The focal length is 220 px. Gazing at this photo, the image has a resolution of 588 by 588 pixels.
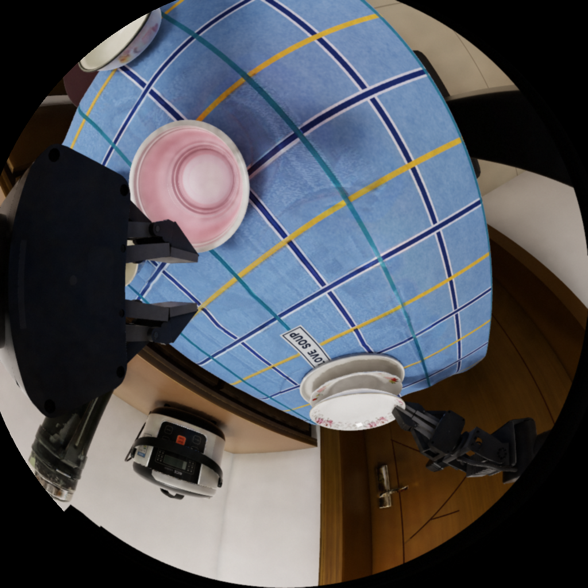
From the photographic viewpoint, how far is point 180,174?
17.9 centimetres

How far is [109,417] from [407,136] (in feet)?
3.01

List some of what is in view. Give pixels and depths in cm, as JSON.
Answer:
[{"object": "rice cooker", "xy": [167, 445], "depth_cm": 31.2}, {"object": "white round dish", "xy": [364, 404], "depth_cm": 36.4}]

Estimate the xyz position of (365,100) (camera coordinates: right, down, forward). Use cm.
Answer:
(6.6, -17.8, 13.7)

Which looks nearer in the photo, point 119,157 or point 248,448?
point 119,157

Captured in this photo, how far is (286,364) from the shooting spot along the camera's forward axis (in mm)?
361

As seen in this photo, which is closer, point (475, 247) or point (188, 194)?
point (188, 194)

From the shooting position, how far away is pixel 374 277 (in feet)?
0.83

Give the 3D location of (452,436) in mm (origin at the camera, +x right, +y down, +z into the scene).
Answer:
(264, 236, 239)

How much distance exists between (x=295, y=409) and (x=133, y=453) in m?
0.42

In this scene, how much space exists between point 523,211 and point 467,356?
2.807 feet

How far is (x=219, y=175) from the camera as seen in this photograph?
0.18m

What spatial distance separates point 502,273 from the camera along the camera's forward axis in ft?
2.04

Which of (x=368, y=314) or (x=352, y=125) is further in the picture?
(x=368, y=314)

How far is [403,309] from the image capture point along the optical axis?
27.8 cm

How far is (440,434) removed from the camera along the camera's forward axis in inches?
9.81

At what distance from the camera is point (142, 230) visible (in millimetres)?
92

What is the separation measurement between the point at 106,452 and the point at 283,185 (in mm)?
816
